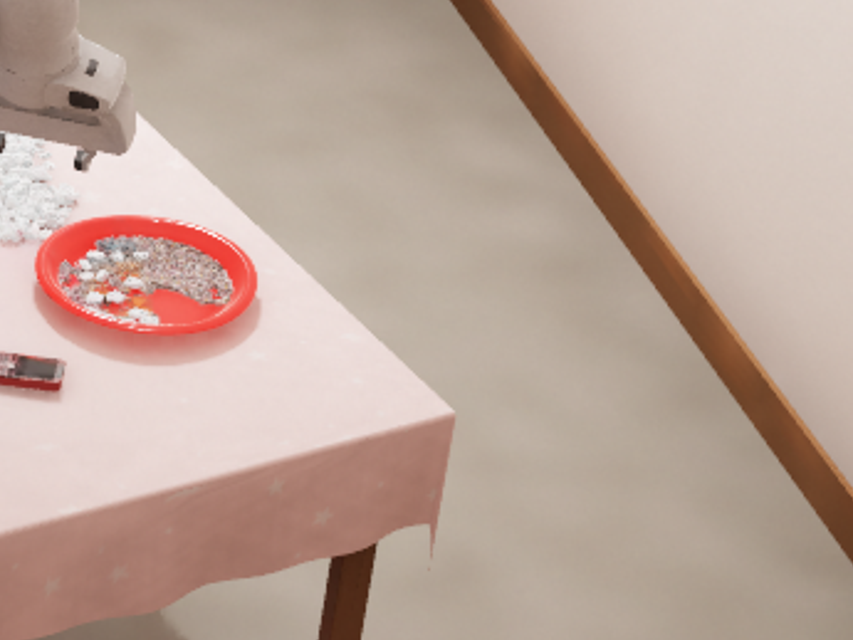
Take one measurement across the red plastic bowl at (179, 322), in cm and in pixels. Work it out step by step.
Real size: about 26.8 cm
Edges: (34, 264), (256, 284)
Size in the image = sqrt((256 - 34)^2 + (284 - 264)^2) = 223 px
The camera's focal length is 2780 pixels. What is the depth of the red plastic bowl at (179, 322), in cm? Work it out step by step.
Distance = focal length * real size / size in the image = 2780 * 26.8 / 223 = 334.1 cm
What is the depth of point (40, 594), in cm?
301.4
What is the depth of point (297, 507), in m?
3.149
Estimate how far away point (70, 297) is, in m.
3.320
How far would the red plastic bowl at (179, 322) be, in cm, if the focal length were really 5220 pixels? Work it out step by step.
Distance = focal length * real size / size in the image = 5220 * 26.8 / 223 = 627.3 cm
